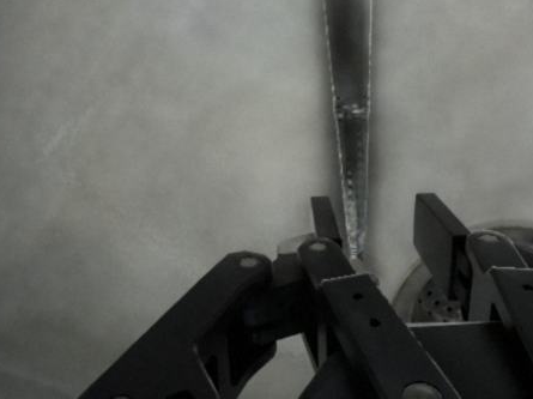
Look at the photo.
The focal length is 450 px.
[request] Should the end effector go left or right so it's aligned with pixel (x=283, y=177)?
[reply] Left, no doubt.
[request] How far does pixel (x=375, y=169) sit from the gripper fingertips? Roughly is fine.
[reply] My estimate: 2 inches.
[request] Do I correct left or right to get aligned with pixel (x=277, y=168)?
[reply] Going by the photo, left.
